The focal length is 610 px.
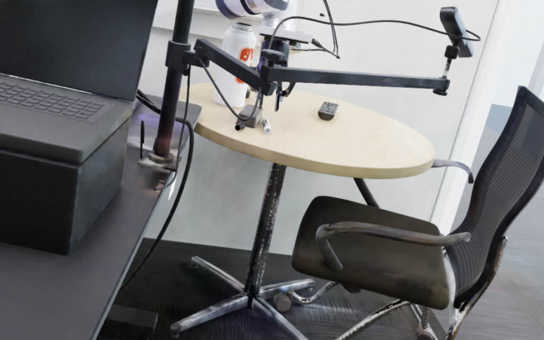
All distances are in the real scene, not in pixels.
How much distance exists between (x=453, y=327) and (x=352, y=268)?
0.289m

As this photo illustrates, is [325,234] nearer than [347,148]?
Yes

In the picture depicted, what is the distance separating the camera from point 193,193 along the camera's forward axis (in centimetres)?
227.0

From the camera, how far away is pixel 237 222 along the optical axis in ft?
7.667

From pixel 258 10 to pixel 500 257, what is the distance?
0.837 m

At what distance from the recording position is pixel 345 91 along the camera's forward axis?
219.7 centimetres

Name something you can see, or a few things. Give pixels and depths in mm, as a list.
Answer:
- robot desk (100, 224): 859 mm
- black mesh office chair (408, 270): 1542 mm
- black remote control (330, 109): 1846 mm

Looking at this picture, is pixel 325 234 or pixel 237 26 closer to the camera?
pixel 325 234

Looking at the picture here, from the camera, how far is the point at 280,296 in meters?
2.010

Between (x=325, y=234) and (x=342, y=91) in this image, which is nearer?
(x=325, y=234)

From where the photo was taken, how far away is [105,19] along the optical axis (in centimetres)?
96.3

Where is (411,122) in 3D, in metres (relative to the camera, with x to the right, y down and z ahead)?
(0.520, -0.177, 2.274)

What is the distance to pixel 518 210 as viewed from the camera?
4.531 ft

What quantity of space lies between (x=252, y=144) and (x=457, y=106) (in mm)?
1121

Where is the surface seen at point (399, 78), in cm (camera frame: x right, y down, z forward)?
(24.8, -17.8, 118.9)

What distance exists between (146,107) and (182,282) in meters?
0.817

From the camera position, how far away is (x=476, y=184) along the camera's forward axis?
1.774m

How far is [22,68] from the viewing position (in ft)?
3.111
